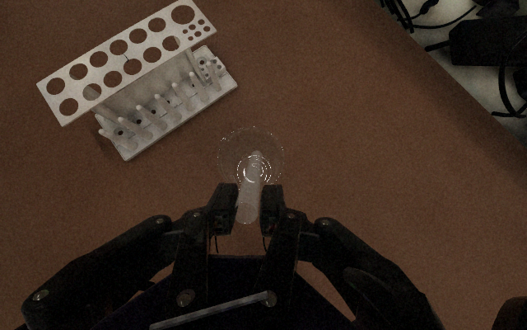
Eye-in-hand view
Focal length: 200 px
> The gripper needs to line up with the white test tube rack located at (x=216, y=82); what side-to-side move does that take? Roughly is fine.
left 6 cm
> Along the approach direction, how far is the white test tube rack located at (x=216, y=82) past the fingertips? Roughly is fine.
~19 cm
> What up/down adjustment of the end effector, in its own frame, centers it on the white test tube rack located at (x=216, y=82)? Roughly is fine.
up 11 cm
